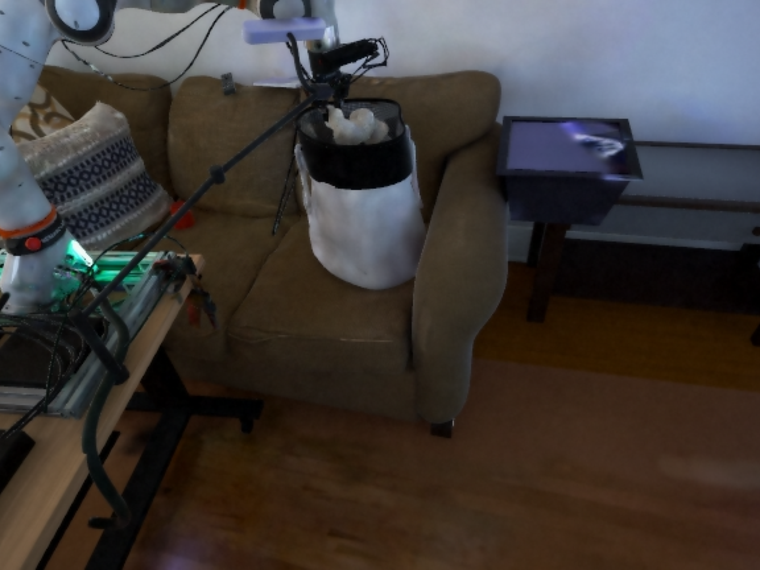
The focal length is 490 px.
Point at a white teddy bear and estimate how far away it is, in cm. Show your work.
Position in the image: (354, 132)
Edges: (326, 124), (387, 129)
Apparent size = sqrt((387 - 326)**2 + (129 - 124)**2) = 61 px
Actual size ~ 17.2 cm
Depth = focal length * actual size / apparent size = 490 * 17.2 / 61 = 138.2 cm
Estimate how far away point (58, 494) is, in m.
0.81
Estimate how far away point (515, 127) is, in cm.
151.9
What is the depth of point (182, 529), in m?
1.47
